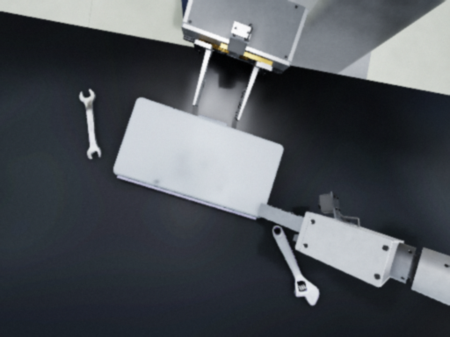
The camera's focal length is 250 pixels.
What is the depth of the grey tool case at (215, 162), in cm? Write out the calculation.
Real span: about 23.6 cm
Edges: (124, 135), (274, 181)
Apparent span = sqrt((274 - 124)^2 + (181 - 135)^2) = 157 px
Distance = focal length * real span / apparent span = 250 * 23.6 / 157 = 37.6 cm
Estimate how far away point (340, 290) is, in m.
0.448
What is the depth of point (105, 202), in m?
0.406
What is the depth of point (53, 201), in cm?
39.7
